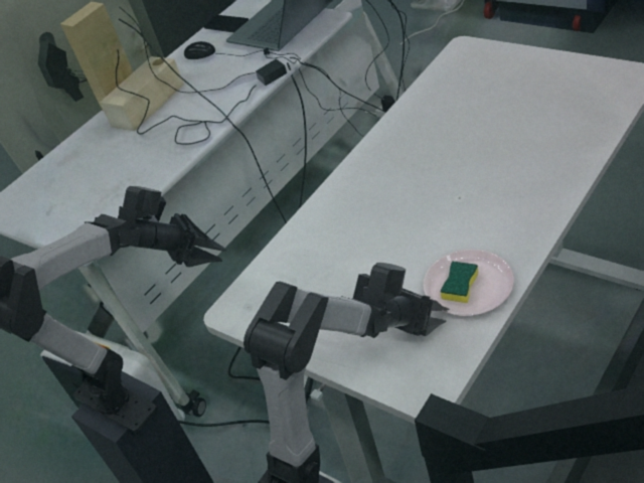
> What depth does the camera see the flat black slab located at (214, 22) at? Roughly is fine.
The flat black slab located at (214, 22) sits 2.8 m from the camera.
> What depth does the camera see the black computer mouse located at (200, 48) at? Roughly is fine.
The black computer mouse located at (200, 48) sits 2.6 m from the camera.
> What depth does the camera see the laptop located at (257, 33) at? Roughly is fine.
The laptop located at (257, 33) sits 2.6 m from the camera.
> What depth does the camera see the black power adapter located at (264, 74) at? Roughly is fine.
The black power adapter located at (264, 74) sits 2.4 m from the camera.
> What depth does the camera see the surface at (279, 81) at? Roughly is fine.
The surface at (279, 81) sits 2.4 m from the camera.
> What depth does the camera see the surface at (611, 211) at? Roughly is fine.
The surface at (611, 211) sits 2.8 m from the camera.
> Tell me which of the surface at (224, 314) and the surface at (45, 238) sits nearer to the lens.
In the comparison between the surface at (224, 314) and the surface at (45, 238), the closer to the camera is the surface at (224, 314).
